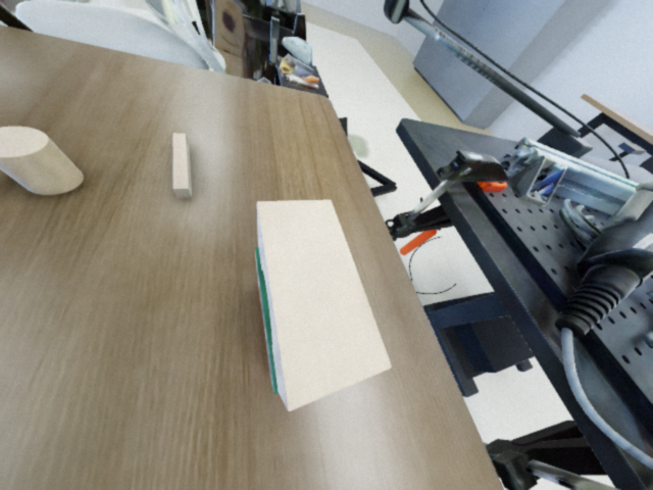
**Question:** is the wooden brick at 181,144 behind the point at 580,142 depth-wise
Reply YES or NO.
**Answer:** NO

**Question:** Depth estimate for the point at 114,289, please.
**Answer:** about 11.5 cm

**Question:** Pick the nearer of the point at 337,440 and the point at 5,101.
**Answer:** the point at 337,440

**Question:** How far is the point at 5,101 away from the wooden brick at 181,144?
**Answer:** about 13.7 cm

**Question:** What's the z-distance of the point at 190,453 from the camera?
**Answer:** about 9.2 cm

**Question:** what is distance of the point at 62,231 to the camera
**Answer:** about 12.3 cm

